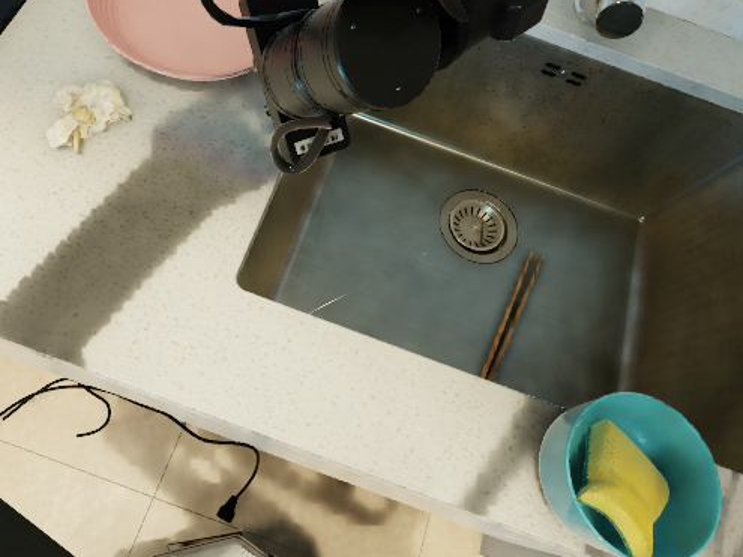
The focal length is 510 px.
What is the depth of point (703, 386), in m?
0.545
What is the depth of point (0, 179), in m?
0.417
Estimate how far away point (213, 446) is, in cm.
116.1
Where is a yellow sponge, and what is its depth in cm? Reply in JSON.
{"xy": [607, 472], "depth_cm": 34.4}
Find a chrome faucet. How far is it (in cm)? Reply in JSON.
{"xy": [628, 14], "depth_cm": 47.9}
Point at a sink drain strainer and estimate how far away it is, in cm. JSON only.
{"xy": [479, 216], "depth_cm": 73.4}
